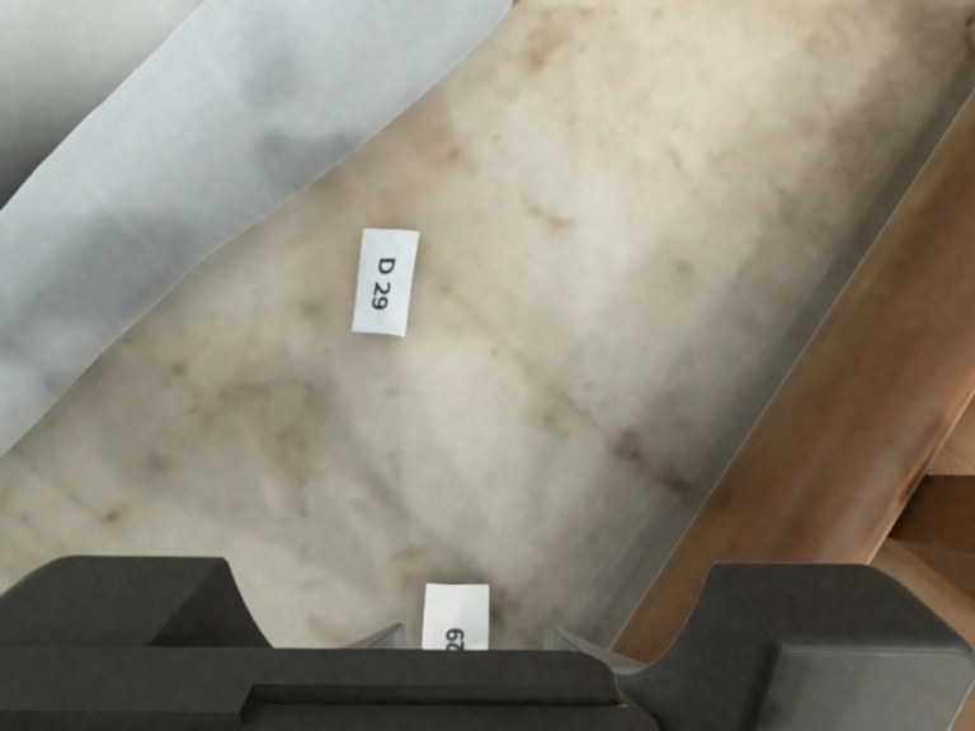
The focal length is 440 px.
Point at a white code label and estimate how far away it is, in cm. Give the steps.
Pixel: (375, 287)
Endpoints: (379, 332), (391, 229)
Apparent size = √((391 − 379)² + (332 − 229)²) = 104 px
True size ≈ 3.6 cm
Distance = focal length × true size / apparent size = 440 × 3.6 / 104 = 15.2 cm
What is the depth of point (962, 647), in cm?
4.0
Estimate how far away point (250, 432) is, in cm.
15.4
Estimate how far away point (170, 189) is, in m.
0.11
